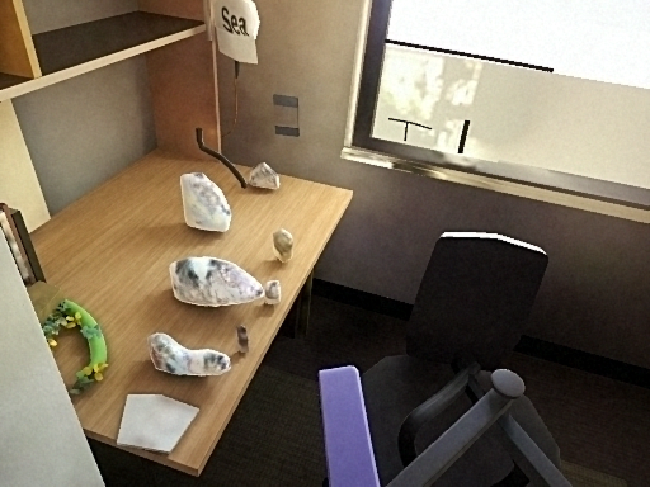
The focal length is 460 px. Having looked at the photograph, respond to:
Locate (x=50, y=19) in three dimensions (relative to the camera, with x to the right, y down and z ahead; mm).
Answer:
(-727, -593, 1209)

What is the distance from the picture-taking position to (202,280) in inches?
40.81

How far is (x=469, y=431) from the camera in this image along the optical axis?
0.457m

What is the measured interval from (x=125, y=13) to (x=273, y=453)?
1.569 meters

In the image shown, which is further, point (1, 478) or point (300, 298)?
point (300, 298)

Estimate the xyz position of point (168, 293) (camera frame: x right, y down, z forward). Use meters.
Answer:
(-0.395, 0.126, 1.153)

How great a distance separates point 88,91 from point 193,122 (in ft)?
1.208

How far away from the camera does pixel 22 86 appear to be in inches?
34.53

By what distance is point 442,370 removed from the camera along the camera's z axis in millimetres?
1386

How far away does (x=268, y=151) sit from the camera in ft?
6.388

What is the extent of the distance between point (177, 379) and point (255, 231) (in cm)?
56.1

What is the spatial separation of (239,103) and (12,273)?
1562 mm

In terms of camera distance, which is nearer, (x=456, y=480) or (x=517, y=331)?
(x=456, y=480)

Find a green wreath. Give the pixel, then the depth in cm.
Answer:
(97, 364), 92.8 cm

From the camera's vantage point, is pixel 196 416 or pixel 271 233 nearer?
pixel 196 416

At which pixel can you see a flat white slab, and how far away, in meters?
(165, 419), 0.871 meters

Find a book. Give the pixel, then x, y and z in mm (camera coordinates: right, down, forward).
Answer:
[6, 211], at (-652, -66, 937)

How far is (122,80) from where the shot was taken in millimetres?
1525

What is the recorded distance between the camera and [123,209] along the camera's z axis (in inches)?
56.43

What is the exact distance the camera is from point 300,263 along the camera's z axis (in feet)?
4.250
